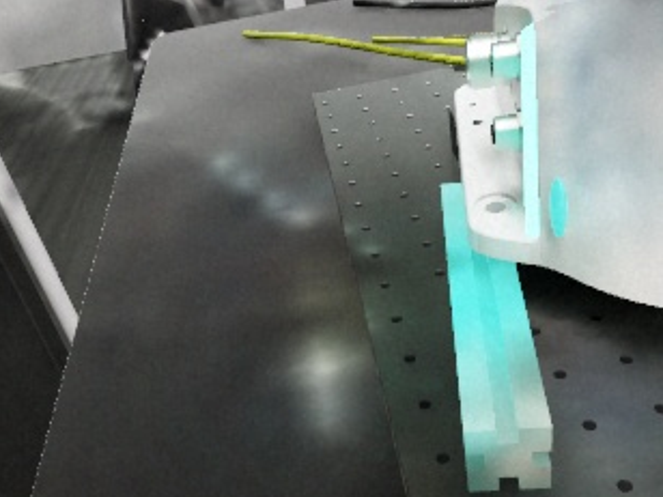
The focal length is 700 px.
Q1. Is pixel column 623, row 57 located more distant from the camera compared to pixel column 326, row 405? (yes/no)
A1. no

Q2. Which has the larger distance to the camera, pixel column 199, row 72 or pixel column 233, row 136? Reply in plain English.
A2. As for pixel column 199, row 72 and pixel column 233, row 136, the farther away is pixel column 199, row 72.

Q3. Pixel column 341, row 82 or pixel column 431, row 95, farther from camera? Reply in plain English.
A3. Comparing pixel column 431, row 95 and pixel column 341, row 82, the more distant object is pixel column 341, row 82.

Q4. How far from the camera would you say pixel column 649, row 11 is? Reply in plain English.
A4. The distance between the camera and pixel column 649, row 11 comes out to 7.8 inches.

Q5. distance pixel column 341, row 82 and pixel column 431, row 95
Reply in plain English.
A5. A string stretched from pixel column 341, row 82 to pixel column 431, row 95 would measure 4.3 inches.

